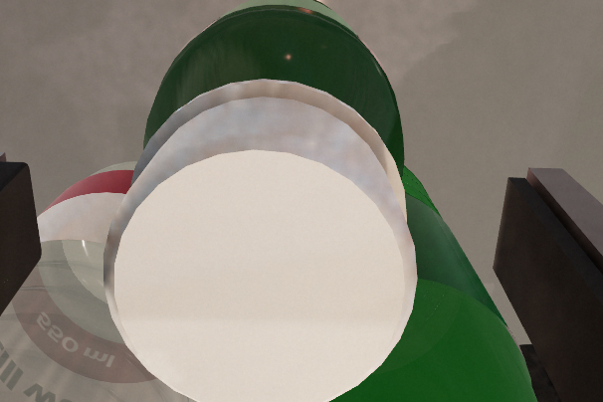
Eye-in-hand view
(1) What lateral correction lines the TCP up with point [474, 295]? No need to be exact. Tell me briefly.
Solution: Something like 0.03 m right.
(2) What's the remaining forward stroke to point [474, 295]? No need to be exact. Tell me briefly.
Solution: Looks like 0.03 m.
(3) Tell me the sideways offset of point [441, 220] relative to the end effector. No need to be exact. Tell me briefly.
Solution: From here, 0.04 m right.
